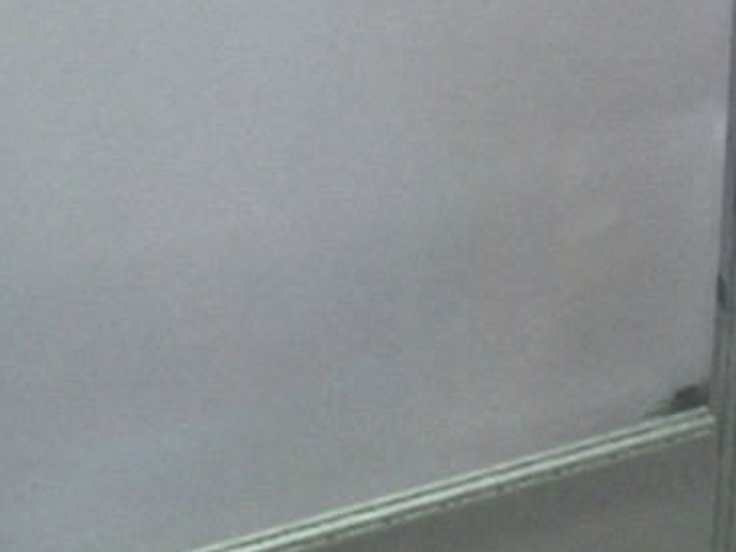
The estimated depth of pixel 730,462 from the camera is 301cm.
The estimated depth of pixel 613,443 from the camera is 292cm.
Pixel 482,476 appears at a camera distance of 290cm.
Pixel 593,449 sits 291cm from the camera.
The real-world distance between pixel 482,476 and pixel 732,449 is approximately 36cm.
